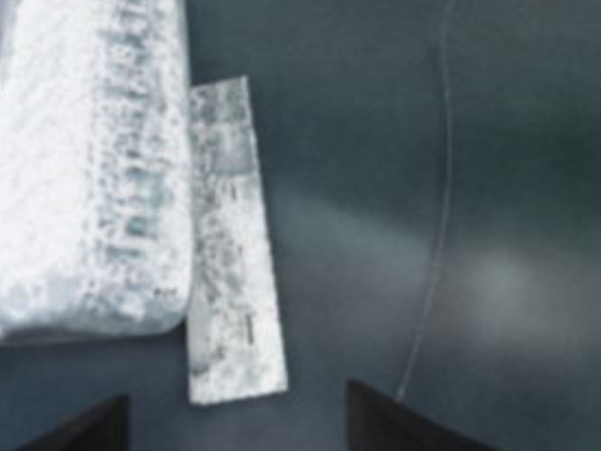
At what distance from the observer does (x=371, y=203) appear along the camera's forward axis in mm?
188

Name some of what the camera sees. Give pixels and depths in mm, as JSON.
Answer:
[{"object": "white plastic-wrapped package", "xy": [107, 144], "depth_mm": 142}]

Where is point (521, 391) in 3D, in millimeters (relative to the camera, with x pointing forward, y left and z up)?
(180, -74, -50)

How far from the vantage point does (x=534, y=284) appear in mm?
188

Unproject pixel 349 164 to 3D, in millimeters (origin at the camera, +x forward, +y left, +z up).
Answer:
(191, -20, 32)

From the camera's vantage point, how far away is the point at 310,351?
17.6cm

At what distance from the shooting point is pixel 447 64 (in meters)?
0.205

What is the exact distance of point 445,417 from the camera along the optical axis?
0.580ft

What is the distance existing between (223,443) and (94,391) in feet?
0.162

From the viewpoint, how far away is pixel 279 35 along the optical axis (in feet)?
0.660

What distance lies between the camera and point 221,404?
0.559 ft

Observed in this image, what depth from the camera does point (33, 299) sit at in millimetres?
131
